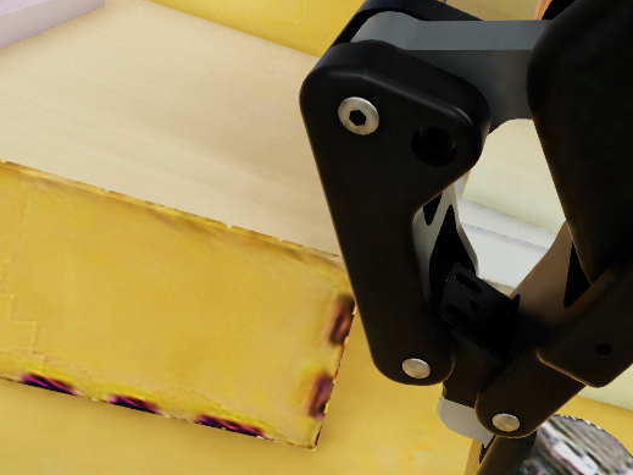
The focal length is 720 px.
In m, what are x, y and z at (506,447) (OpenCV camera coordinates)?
(0.036, 0.040, 0.130)

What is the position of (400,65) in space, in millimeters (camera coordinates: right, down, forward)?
(11, -21, 91)

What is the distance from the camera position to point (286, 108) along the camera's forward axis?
17.67 inches

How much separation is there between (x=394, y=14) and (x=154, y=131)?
30.1 centimetres

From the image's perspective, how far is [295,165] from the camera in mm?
390

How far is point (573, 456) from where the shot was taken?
0.490 ft

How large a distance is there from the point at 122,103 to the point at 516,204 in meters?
0.223

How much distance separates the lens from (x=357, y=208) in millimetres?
102

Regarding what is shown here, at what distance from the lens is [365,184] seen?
9.9 centimetres

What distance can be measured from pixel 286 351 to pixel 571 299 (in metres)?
0.124

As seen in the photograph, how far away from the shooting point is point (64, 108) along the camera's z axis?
0.388 meters

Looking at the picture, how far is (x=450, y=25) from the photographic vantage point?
0.097 metres

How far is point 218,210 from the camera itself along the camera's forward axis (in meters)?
0.338

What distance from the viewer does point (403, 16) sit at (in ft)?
0.327

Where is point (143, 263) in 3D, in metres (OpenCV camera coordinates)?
(-0.044, 0.007, 0.212)
